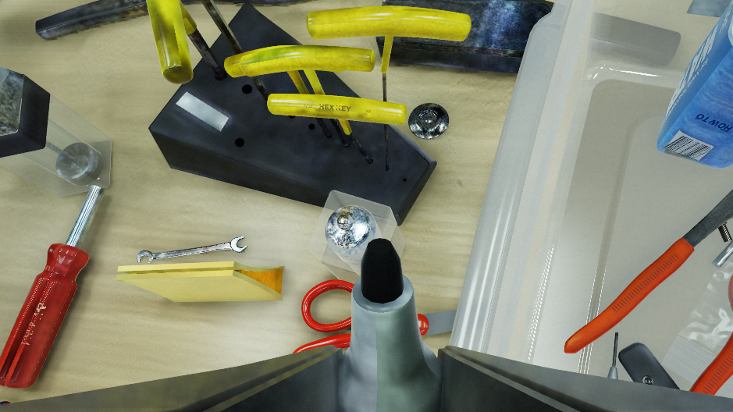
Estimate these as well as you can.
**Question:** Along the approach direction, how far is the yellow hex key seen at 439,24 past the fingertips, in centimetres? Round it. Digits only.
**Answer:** 20

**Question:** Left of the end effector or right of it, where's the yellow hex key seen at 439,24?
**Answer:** right

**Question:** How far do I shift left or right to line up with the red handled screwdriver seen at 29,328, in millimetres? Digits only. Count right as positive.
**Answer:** -254

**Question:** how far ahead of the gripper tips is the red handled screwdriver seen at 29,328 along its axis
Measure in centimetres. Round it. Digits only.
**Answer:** 21

